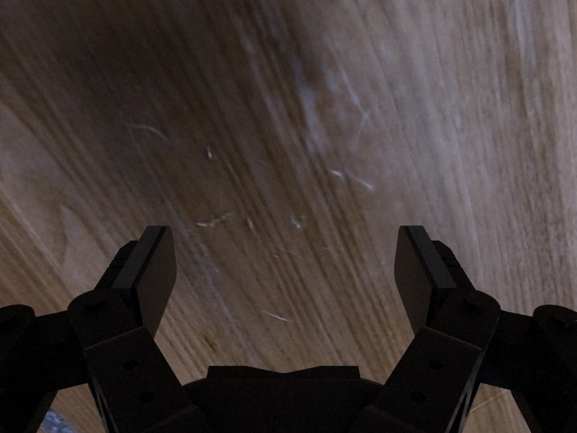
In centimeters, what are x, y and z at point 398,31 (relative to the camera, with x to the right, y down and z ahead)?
(4.9, -8.1, 20.2)

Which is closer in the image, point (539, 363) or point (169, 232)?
point (539, 363)

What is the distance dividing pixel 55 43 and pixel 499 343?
21.3cm

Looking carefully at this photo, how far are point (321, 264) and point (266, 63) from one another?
112 mm

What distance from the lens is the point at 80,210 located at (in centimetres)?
24.4

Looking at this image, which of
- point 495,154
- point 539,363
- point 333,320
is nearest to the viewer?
point 539,363

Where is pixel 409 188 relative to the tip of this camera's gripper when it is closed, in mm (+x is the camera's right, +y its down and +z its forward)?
(63, -25, 78)

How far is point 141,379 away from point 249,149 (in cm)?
15.8

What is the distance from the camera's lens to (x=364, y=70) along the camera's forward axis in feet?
0.69

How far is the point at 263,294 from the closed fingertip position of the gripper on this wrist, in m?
0.12

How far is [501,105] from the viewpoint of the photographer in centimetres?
21.5

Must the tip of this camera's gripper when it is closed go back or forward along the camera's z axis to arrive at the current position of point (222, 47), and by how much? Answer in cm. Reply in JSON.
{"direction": "forward", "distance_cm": 4.9}

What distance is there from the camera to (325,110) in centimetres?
21.8

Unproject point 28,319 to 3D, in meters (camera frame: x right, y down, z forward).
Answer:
(-0.060, 0.024, 0.105)

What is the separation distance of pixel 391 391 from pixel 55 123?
0.684ft

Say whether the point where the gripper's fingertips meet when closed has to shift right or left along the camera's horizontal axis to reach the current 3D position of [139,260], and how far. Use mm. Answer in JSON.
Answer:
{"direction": "left", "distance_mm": 41}

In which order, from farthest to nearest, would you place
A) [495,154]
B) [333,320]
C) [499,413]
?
[499,413] > [333,320] > [495,154]

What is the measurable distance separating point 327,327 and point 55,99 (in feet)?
0.63

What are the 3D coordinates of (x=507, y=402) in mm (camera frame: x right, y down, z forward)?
(146, 124, 304)

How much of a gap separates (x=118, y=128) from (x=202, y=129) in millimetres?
41

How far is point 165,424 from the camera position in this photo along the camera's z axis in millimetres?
72

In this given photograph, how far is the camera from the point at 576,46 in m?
0.20

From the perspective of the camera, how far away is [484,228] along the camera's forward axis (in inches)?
9.64

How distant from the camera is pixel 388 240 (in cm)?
24.9

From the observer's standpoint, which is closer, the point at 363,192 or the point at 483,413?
the point at 363,192

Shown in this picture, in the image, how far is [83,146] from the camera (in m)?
0.23

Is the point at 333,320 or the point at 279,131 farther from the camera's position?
the point at 333,320
